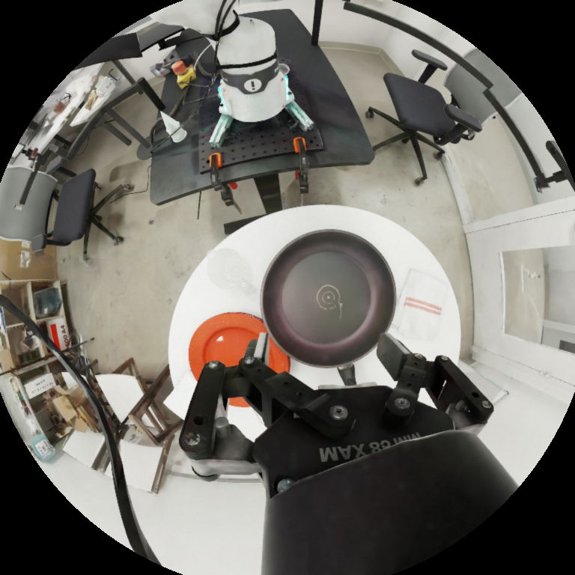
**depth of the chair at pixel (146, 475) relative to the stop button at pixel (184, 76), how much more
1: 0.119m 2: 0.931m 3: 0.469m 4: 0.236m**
4: 0.236m

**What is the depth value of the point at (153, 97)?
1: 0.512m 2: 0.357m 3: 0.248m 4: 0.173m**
2: 0.357m

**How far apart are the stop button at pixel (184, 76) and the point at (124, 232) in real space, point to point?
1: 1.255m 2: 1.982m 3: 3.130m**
1: 1.255m

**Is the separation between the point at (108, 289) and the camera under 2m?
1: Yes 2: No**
1: Yes

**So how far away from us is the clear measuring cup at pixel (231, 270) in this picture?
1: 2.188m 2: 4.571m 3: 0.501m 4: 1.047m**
3: 0.501m

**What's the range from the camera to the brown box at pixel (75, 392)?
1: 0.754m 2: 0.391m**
1: 0.754m

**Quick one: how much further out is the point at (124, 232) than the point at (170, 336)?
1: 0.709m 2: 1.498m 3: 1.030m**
1: 0.709m

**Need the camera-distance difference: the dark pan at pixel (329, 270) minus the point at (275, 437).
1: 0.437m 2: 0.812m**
1: 0.437m

